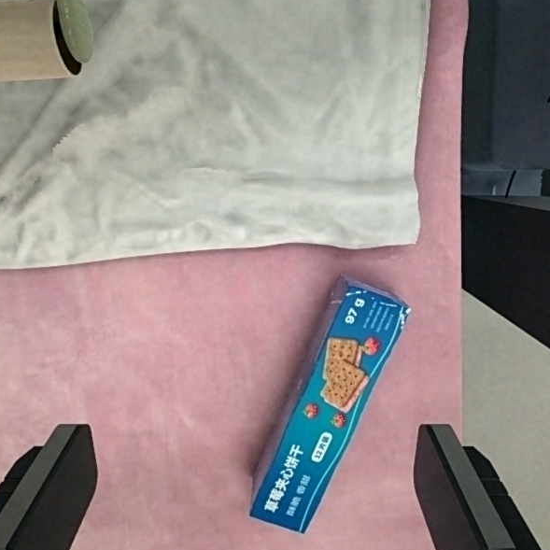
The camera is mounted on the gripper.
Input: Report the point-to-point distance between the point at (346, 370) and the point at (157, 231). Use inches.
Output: 7.4 inches
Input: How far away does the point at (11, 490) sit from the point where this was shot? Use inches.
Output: 4.1 inches
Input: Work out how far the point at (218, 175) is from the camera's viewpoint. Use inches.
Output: 14.7 inches
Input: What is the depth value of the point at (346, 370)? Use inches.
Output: 14.5 inches
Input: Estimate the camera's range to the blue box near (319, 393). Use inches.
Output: 14.6 inches
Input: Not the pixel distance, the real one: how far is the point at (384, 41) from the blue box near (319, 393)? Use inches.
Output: 10.7 inches
